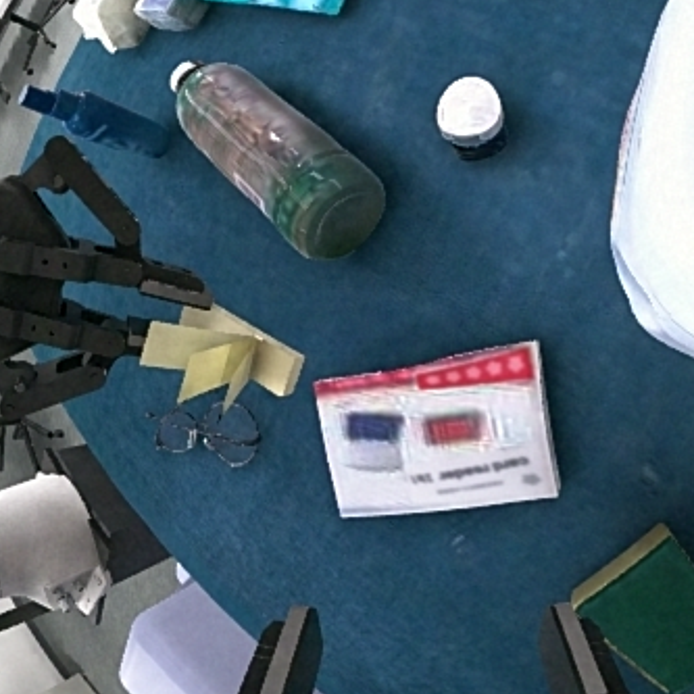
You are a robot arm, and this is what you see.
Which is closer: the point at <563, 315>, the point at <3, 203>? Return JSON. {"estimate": "point at <3, 203>"}
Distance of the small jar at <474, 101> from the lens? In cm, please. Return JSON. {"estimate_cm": 21.1}
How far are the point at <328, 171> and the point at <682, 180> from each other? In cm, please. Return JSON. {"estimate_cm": 17.2}
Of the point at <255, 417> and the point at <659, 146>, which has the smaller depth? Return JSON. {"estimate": "point at <659, 146>"}
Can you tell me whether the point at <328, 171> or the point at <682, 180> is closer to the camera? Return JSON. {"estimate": "point at <682, 180>"}
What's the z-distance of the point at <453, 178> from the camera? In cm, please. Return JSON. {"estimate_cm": 24.9}
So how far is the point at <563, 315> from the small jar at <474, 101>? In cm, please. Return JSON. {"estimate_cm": 12.8}
